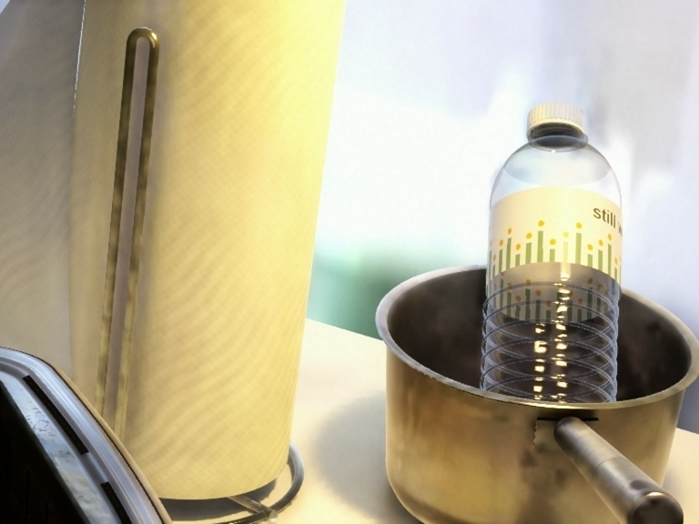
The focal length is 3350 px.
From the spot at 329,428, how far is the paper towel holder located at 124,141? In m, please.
Close to 0.25 m.
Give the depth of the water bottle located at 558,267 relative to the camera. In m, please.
Approximately 1.55 m.
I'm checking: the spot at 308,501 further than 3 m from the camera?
No.
